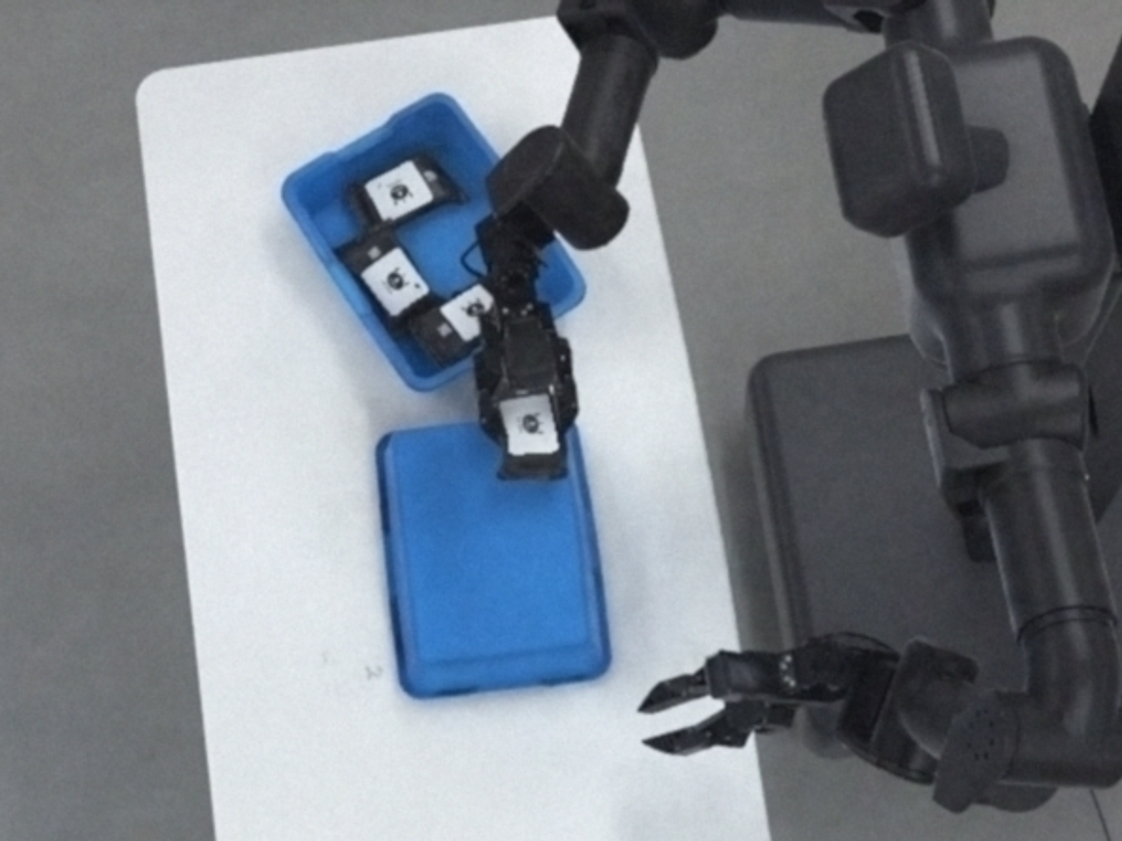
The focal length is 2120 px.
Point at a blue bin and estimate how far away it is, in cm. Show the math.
Pixel: (517, 587)
Opposite edges: (384, 567), (597, 544)
Apparent size = sqrt((597 - 384)^2 + (567 - 544)^2) = 214 px
Real size ≈ 24.2 cm
Distance from the camera = focal length * real size / apparent size = 2120 * 24.2 / 214 = 239.7 cm
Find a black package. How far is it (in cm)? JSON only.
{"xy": [404, 291], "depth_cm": 246.3}
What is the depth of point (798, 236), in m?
3.341
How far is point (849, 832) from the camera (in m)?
3.060
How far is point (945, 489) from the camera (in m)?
1.858
